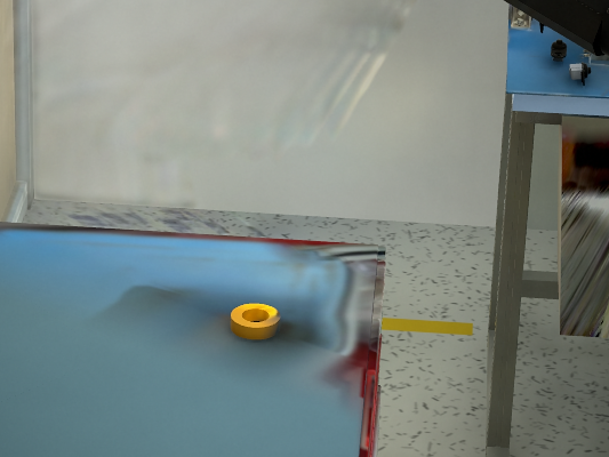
Operator: the depth at the yellow tape at 265,312, in m? Number only.
Robot: 3.88
Operator: What is the depth value of point 506,187, in m? Number only.
Robot: 4.55
Operator: How far is the yellow tape at 265,312 away from point 201,406, in m? Number only.
Robot: 0.25
